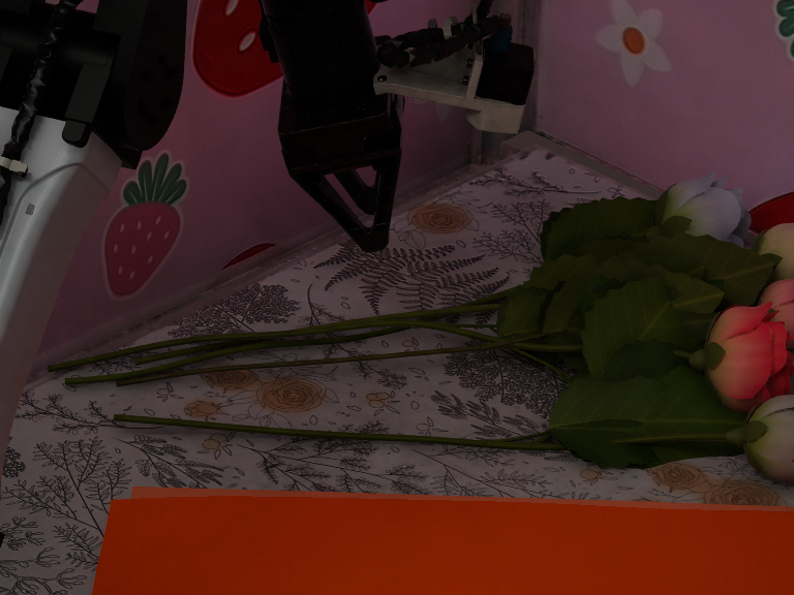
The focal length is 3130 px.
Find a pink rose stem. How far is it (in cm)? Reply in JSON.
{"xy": [759, 358], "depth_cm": 183.6}
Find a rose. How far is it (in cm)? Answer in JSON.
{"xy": [619, 396], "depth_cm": 185.0}
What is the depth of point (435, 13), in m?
2.136
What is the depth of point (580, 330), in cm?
189.7
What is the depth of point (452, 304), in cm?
197.4
